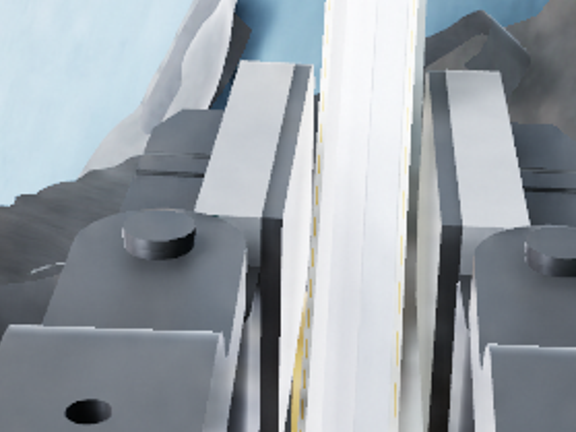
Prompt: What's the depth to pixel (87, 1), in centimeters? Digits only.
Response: 42.2

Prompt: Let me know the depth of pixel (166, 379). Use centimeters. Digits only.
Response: 9.0

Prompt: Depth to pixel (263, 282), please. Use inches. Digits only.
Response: 4.9

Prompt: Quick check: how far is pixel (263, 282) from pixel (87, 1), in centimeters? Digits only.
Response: 30.7

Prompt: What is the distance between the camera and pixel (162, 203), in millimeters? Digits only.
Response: 134

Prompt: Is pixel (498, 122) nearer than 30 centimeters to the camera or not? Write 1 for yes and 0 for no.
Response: 1

